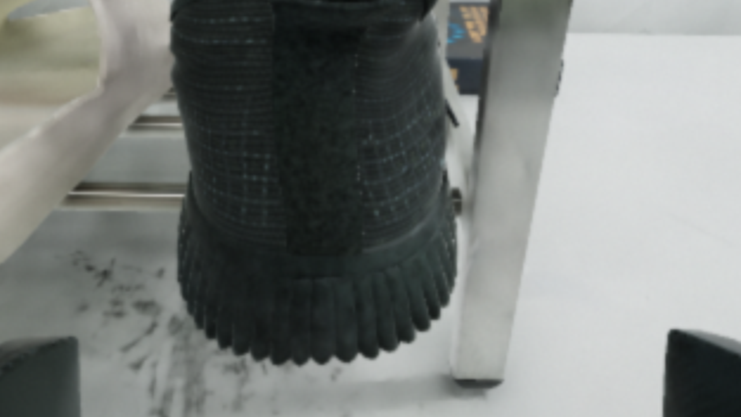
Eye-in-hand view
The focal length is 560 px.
You're trying to reach the spot at pixel (x=10, y=245). Move left or right?

Left.

You're trying to reach the spot at pixel (x=630, y=356). Move left or right?

Right.

Advance the TCP 0.023 m along its approach direction: would it remain short of the black shoe at (x=339, y=181)?

Yes.

The black shoe at (x=339, y=181), left or right of the fingertips, and how much?

0.006 m to the left.

What's the camera's distance to the spot at pixel (x=10, y=245)?

0.182 m.

